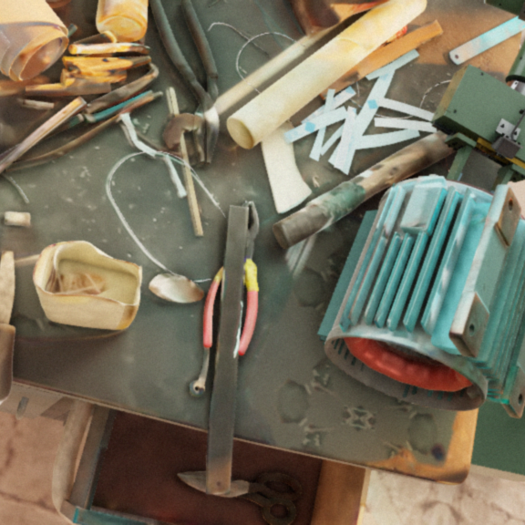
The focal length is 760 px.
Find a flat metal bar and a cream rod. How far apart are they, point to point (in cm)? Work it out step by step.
Flat metal bar: pixel (230, 300), depth ≈ 87.9 cm
Cream rod: pixel (329, 60), depth ≈ 94.7 cm
Offset in the image plane ≈ 31.8 cm
Depth offset = 94.7 - 87.9 = 6.8 cm
Total distance = √(offset in the image plane² + depth offset²) = √(31.8² + 6.8²) = 32.5 cm
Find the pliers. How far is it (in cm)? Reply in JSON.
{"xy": [207, 102], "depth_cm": 92.5}
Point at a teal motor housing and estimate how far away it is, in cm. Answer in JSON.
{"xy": [423, 301], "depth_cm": 76.6}
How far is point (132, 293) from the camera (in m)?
0.86
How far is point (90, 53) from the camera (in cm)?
87.1
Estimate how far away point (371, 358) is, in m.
0.87
